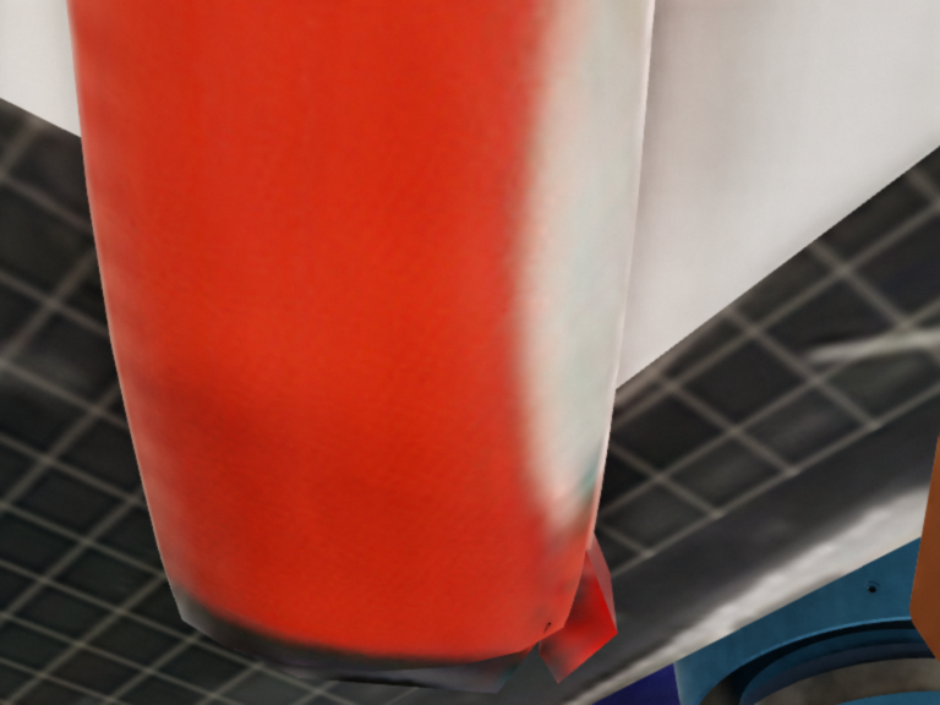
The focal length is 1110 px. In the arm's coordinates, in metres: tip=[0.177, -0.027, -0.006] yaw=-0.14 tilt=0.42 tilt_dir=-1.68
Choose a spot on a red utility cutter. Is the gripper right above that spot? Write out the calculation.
Red utility cutter: at (437, 441)
Spot straight below the gripper: (453, 372)
Offset right in the image ≈ -0.001 m
Offset up in the image ≈ -0.007 m
Image right, in the arm's axes = (cos(yaw), sin(yaw)) = (cos(-0.14), sin(-0.14)) = (0.990, -0.140)
Image up, in the arm's axes = (-sin(yaw), cos(yaw)) = (0.140, 0.990)
Move = offset right × image right + offset up × image up = -0.001 × (0.990, -0.140) + (-0.007) × (0.140, 0.990) = (-0.002, -0.007) m
Goal = tip + move = (0.177, -0.027) + (-0.002, -0.007) = (0.175, -0.034) m
Length of the move = √((-0.002)² + (-0.007)²) = 0.007 m
Lined up (within 0.02 m)? 0.007 < 0.02, so yes
